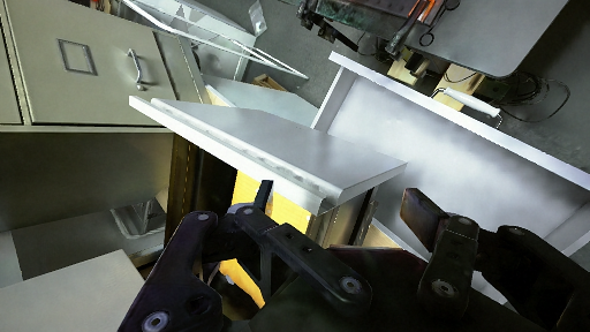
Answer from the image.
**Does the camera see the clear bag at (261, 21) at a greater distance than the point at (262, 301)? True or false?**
True

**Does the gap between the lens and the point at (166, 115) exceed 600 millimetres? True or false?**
False

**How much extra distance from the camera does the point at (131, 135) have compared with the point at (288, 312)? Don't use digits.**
Five hundred thirty millimetres

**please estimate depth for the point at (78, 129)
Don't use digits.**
Five hundred six millimetres

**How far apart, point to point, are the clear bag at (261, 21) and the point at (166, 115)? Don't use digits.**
One thousand seven hundred seventy-eight millimetres

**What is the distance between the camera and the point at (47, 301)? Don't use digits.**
Three hundred forty-nine millimetres

